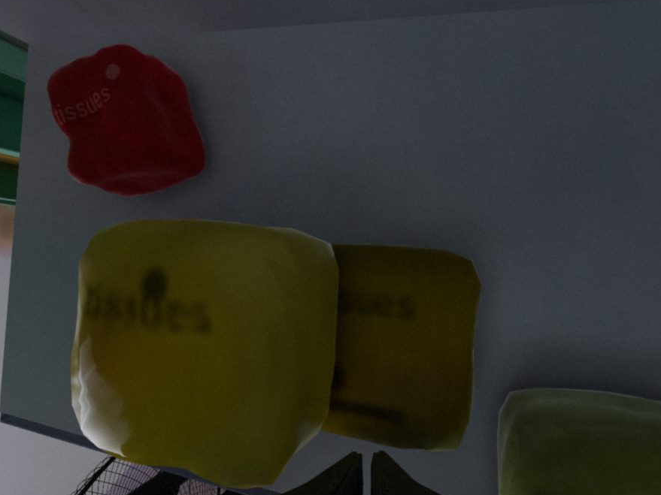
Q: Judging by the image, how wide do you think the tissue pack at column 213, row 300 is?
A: Approx. 10.8cm.
